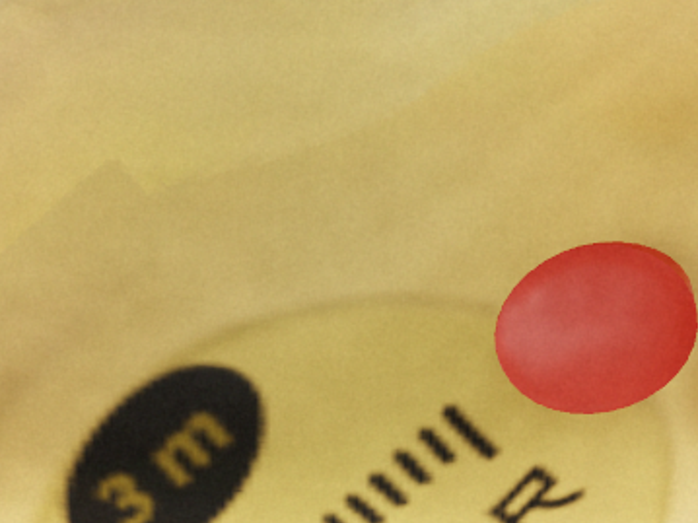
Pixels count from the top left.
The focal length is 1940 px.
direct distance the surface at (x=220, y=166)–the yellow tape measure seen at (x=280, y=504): 20 mm
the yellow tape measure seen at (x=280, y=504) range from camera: 109 mm
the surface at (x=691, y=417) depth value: 113 mm
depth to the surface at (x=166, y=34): 104 mm
